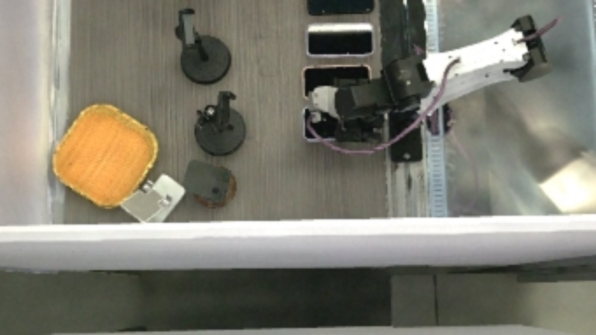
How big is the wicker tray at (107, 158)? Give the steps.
Physical span: about 20.1 cm
Edge pixels: (79, 194), (130, 117)
Span in the image = sqrt((130 - 79)^2 + (194 - 117)^2) = 92 px
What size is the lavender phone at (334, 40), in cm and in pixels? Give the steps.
Physical span: about 14.8 cm
Edge pixels: (307, 40), (373, 40)
Span in the image = 373 - 307 = 66 px
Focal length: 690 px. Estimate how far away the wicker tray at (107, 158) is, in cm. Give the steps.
Distance from the camera = focal length * physical span / span in the image = 690 * 20.1 / 92 = 150.8 cm
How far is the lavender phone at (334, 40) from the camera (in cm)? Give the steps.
Distance from the camera = focal length * physical span / span in the image = 690 * 14.8 / 66 = 154.7 cm
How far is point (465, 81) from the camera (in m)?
1.322
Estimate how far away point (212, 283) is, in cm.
225.4
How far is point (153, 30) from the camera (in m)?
1.576
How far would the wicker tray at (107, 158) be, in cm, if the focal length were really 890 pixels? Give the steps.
Distance from the camera = focal length * physical span / span in the image = 890 * 20.1 / 92 = 194.4 cm
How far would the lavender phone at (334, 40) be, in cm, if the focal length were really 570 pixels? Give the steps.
Distance from the camera = focal length * physical span / span in the image = 570 * 14.8 / 66 = 127.8 cm
